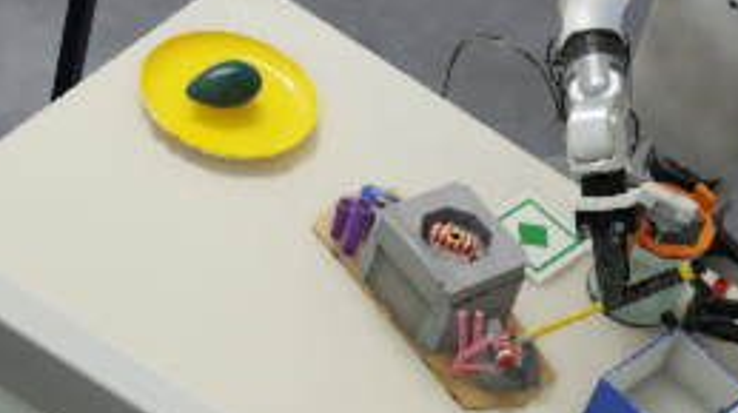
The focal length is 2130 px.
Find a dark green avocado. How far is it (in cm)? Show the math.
Location: (217, 78)
Endpoints: (185, 85), (262, 85)
Apparent span = 262 - 185 = 77 px
Physical span: about 8.5 cm
Distance from the camera = focal length * physical span / apparent span = 2130 * 8.5 / 77 = 235.1 cm
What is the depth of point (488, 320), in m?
2.260
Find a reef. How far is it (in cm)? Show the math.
Location: (451, 337)
Endpoints: (398, 330), (512, 234)
Apparent span = sqrt((512 - 398)^2 + (330 - 234)^2) = 149 px
Physical span: about 15.8 cm
Distance from the camera = focal length * physical span / apparent span = 2130 * 15.8 / 149 = 225.9 cm
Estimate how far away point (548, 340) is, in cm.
230.7
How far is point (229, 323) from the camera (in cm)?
218.9
